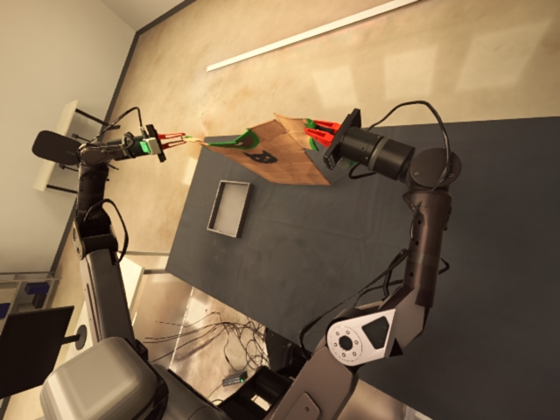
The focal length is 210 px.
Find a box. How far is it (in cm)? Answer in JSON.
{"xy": [233, 219], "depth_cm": 107.8}
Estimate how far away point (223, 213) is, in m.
1.122
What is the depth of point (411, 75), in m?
1.704
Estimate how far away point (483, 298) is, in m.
0.570
